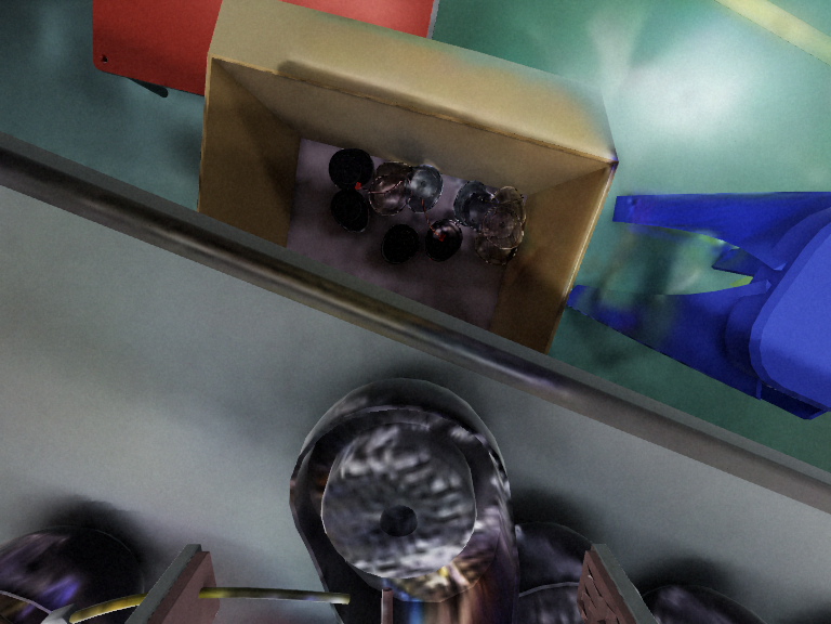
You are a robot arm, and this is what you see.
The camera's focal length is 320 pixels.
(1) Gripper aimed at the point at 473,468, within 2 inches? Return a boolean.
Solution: True
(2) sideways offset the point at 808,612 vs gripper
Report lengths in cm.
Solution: Approximately 19.1 centimetres to the right.
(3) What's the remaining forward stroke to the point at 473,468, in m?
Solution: I'd say 0.022 metres.
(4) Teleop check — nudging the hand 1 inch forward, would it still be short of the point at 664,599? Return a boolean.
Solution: True
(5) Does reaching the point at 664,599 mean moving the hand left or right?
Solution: Right for the point at 664,599.
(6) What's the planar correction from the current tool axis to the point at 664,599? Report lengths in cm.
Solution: It's 11.1 centimetres to the right and 6.3 centimetres down.
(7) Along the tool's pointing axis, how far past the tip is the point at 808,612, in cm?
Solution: It's 4.8 centimetres.
